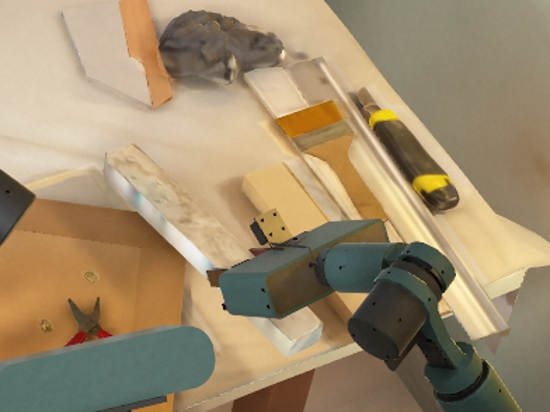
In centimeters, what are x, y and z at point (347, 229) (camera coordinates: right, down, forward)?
(6.8, 2.2, 206.7)

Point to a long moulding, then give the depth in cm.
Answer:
(380,174), 233.8 cm

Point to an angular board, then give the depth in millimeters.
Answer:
(94, 32), 2421 millimeters

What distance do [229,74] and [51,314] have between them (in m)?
0.383

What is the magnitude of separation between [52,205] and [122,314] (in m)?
0.156

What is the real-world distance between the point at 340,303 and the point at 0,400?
832mm

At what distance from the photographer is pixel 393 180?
2.337 m

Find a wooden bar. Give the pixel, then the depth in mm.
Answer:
(192, 220), 2184 mm

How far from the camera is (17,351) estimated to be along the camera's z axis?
6.893 feet

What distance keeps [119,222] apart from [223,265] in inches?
5.73

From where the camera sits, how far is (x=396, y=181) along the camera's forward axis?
2.336 m

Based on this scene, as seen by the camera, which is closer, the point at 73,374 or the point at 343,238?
the point at 73,374

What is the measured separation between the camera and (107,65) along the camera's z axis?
2.390 metres

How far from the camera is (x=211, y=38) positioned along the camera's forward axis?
239.2cm

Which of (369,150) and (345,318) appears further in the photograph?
(369,150)

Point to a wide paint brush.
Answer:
[306, 128]

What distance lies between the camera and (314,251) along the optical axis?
6.649ft

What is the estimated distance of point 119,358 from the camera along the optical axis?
1435 millimetres

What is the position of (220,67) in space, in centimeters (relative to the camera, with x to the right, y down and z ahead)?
(-5.9, -15.1, 237.6)

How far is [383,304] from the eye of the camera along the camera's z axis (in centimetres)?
187.8
